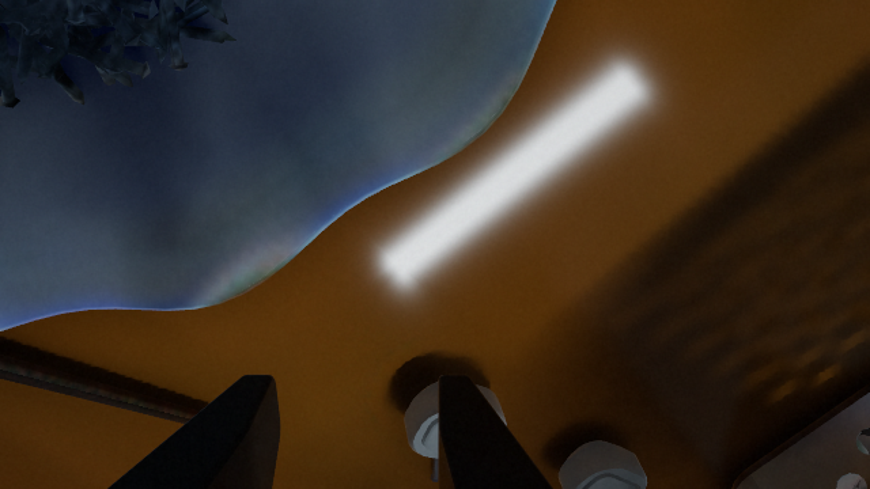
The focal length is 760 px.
Depth of the surface at (725, 486) from the viewer? Use a full sentence.
From the viewpoint of this photo, the surface at (725, 486) is 22.7 centimeters away.

Depth of the surface at (4, 372) from the viewer? Use a full sentence.
From the viewpoint of this photo, the surface at (4, 372) is 14.5 centimeters away.

Depth of the surface at (461, 30) from the viewer? Use a full sentence.
From the viewpoint of this photo, the surface at (461, 30) is 10.9 centimeters away.

Estimate the sideways and vertical offset of the surface at (725, 486) from the gripper's line of sight. Use a full sentence.
Lining up the fingers on the surface at (725, 486) means moving them 9.7 centimeters to the right and 9.9 centimeters down.

Would a move to the left bring the gripper in line with the surface at (4, 372)? (Y/N)
Y.

